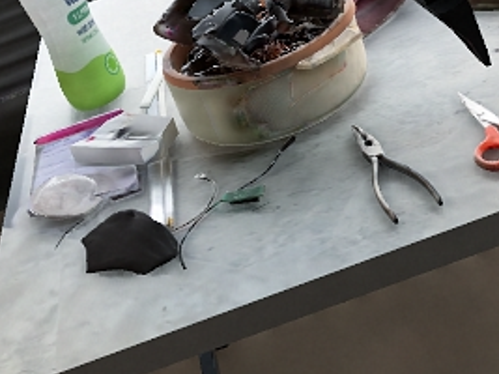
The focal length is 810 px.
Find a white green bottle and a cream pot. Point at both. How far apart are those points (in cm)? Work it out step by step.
White green bottle: at (49, 8), depth ≈ 95.2 cm
Cream pot: at (311, 83), depth ≈ 74.8 cm
Gap in the image plane ≈ 29.1 cm
Depth gap = 95.2 - 74.8 = 20.4 cm
Total distance = √(gap in the image plane² + depth gap²) = √(29.1² + 20.4²) = 35.5 cm
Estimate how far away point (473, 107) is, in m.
0.688
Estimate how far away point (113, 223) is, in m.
0.722
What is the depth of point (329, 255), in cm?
60.6
